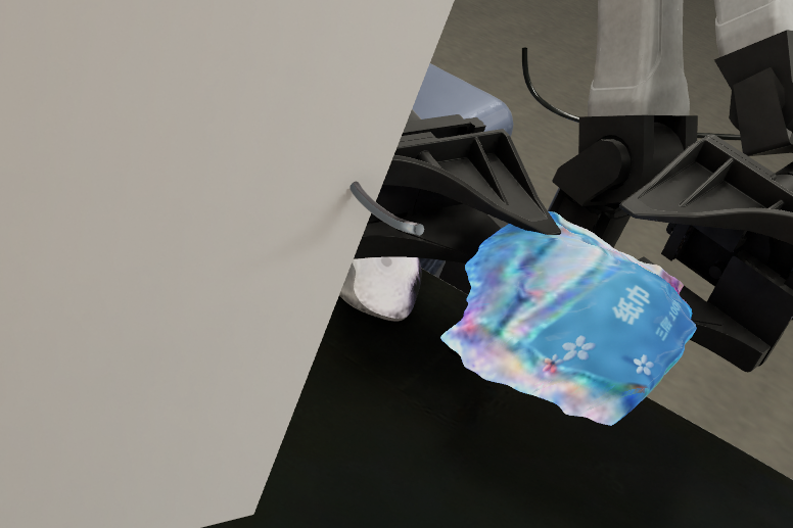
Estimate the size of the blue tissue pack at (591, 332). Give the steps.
Actual size ≈ 13.0 cm
Edges: (465, 267), (667, 371)
Apparent size = √((667 − 465)² + (371 − 267)²) = 227 px
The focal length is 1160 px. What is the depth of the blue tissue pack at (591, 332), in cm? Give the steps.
Depth = focal length × actual size ÷ apparent size = 1160 × 13.0 ÷ 227 = 66.4 cm
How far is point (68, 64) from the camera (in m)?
0.340
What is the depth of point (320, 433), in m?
0.672
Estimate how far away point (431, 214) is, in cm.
76.1
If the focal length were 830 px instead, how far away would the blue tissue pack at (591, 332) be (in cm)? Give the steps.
Depth = focal length × actual size ÷ apparent size = 830 × 13.0 ÷ 227 = 47.5 cm
